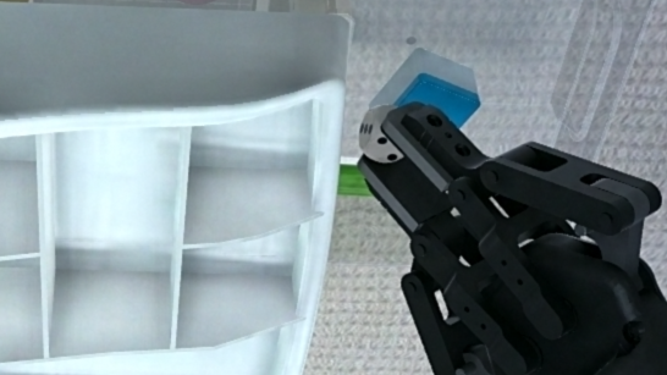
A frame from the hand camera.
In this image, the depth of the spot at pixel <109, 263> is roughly 54.7 cm.
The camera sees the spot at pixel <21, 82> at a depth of 43.8 cm.
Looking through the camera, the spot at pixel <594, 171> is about 52.9 cm away.
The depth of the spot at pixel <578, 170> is 53.0 cm.
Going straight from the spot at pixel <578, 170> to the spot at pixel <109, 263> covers 17.3 cm.
